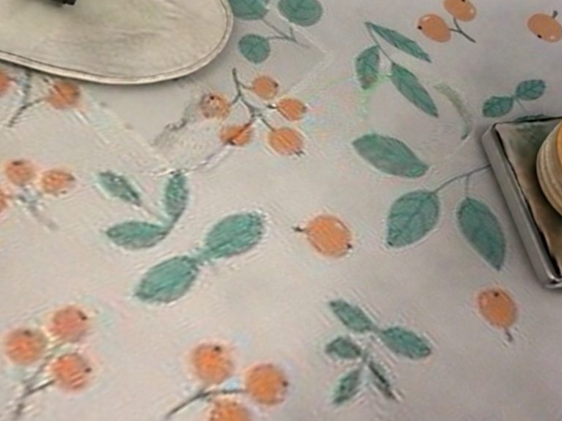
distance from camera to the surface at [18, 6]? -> 15.9 inches
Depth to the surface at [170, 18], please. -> 16.3 inches
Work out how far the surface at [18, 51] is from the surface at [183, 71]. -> 3.9 inches
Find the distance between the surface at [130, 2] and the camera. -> 16.2 inches
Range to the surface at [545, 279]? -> 15.6 inches
